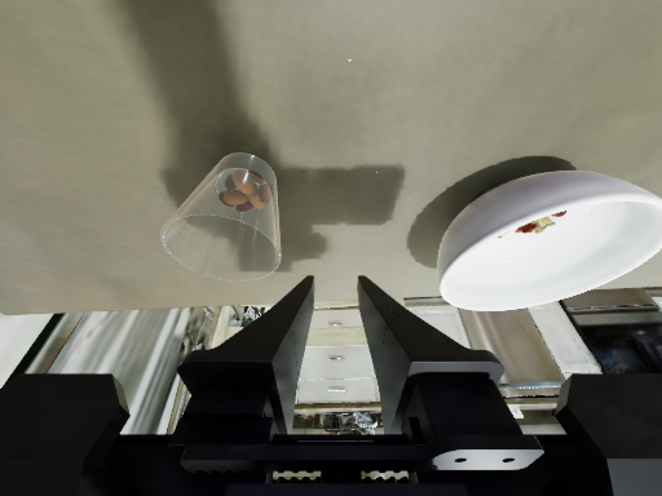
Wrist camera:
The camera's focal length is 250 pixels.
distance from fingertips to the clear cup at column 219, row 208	79 millimetres
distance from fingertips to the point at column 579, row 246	259 millimetres
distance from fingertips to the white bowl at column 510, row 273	243 millimetres
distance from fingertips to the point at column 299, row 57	137 millimetres
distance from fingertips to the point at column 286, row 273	210 millimetres
